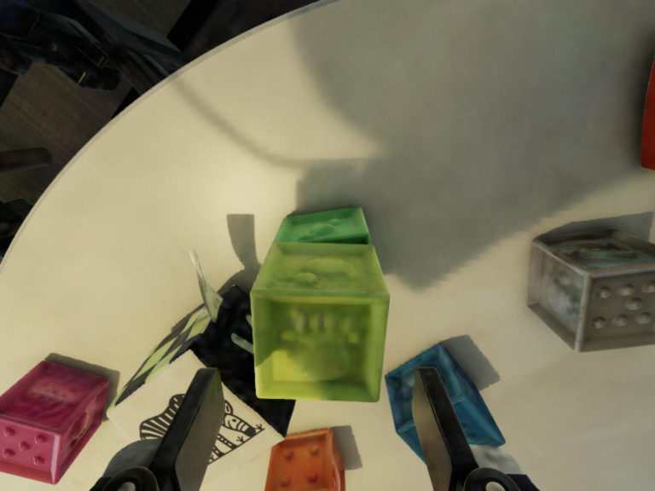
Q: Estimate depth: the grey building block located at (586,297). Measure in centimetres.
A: 19.1 cm.
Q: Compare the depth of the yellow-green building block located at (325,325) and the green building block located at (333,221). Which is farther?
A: The green building block.
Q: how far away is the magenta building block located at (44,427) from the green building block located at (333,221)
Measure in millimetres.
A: 242 mm.
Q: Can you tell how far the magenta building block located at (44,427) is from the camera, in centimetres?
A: 23.3 cm.
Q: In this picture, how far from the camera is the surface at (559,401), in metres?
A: 0.288 m.
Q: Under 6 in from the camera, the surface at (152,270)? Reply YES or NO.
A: NO.
